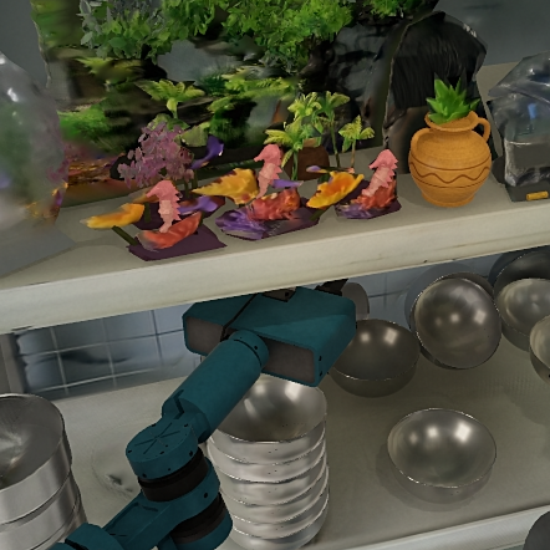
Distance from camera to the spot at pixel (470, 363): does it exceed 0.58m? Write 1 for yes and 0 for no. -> 1
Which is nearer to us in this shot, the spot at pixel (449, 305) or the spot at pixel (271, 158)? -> spot at pixel (271, 158)
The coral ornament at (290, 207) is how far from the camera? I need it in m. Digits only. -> 0.854
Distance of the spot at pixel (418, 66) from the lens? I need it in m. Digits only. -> 0.869
